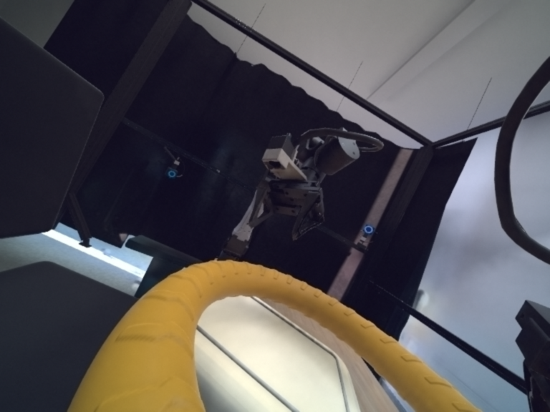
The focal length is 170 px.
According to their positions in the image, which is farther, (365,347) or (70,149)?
(70,149)

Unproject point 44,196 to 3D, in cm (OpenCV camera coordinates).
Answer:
(-65.9, -2.8, 47.7)

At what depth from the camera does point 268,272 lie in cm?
23.1

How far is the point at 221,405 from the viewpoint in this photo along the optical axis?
0.424 feet

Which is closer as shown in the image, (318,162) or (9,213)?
(318,162)

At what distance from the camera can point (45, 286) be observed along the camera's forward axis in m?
0.447

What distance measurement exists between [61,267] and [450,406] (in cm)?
89.4

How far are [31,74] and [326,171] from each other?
69.3cm

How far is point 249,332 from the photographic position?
0.655 ft

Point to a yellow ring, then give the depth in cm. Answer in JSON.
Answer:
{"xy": [170, 314], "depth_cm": 8.3}

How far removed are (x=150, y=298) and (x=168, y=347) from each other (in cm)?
3.7

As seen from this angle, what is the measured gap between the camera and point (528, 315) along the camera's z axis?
0.283ft

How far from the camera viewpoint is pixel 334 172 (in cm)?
32.5

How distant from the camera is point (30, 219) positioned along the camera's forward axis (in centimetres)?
46.5

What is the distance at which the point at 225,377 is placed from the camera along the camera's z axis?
0.140 meters

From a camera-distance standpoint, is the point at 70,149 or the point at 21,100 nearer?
the point at 21,100

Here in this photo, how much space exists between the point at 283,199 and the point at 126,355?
0.284 meters

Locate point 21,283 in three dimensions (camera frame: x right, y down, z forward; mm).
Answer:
(-645, 197, 425)
